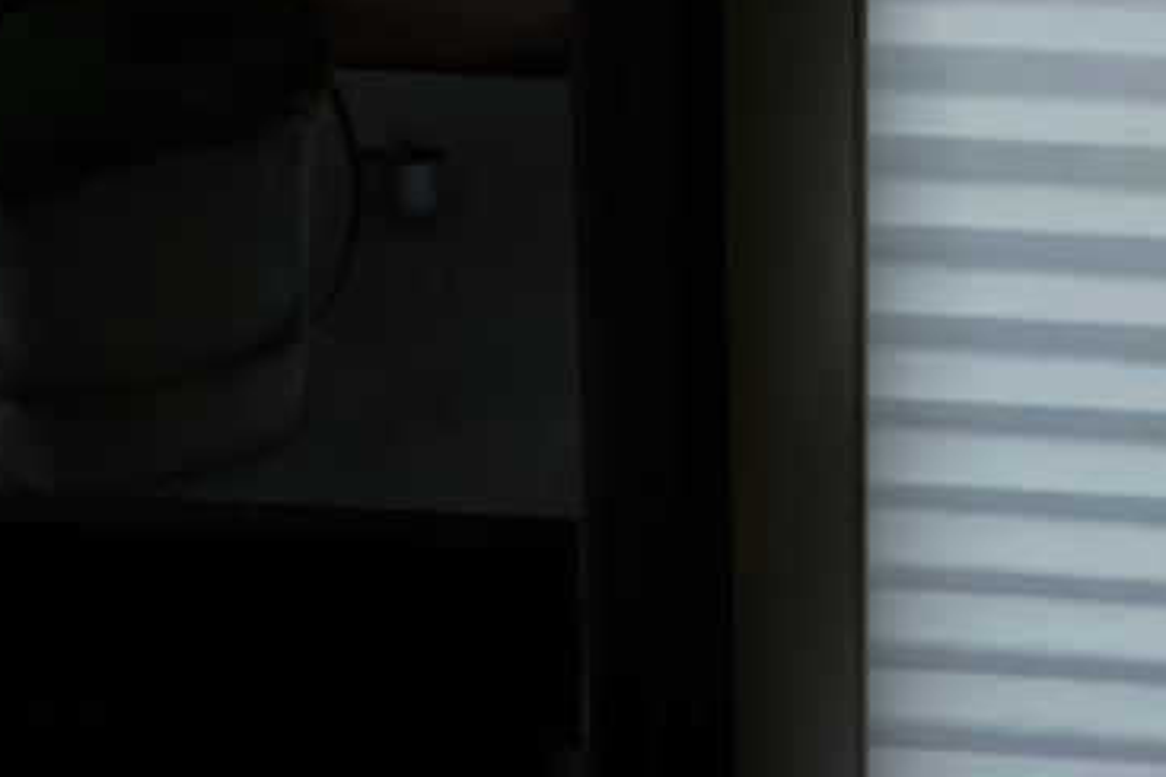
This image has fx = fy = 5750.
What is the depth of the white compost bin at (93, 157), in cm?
337.4
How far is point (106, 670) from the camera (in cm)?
316.7
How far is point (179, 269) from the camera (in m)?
3.26
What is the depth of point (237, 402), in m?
3.33
